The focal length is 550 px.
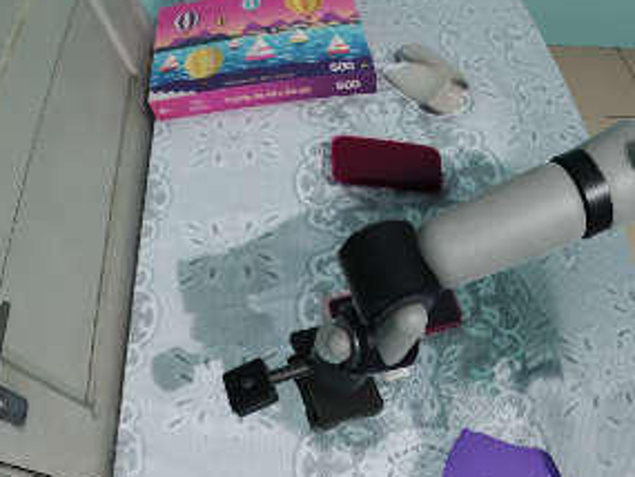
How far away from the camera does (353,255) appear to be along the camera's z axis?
1.270 feet

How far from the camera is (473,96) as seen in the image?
3.040 ft

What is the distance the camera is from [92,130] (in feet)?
2.512

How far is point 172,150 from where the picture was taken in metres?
0.929

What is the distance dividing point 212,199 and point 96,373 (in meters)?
0.331

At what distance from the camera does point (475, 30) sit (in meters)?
1.018

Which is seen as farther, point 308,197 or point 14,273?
point 308,197

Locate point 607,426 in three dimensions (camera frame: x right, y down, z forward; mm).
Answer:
(393, 220, 634)

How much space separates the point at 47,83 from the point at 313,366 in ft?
1.575

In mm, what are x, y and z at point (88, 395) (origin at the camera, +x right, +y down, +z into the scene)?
(-297, 204, 654)

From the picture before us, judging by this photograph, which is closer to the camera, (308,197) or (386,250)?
(386,250)

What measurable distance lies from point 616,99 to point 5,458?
7.249 ft

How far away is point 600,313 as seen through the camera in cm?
71.3

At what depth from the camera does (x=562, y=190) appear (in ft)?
1.197

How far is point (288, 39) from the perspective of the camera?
97.2 cm

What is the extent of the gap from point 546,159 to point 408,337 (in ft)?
1.966

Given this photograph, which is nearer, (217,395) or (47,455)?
(47,455)
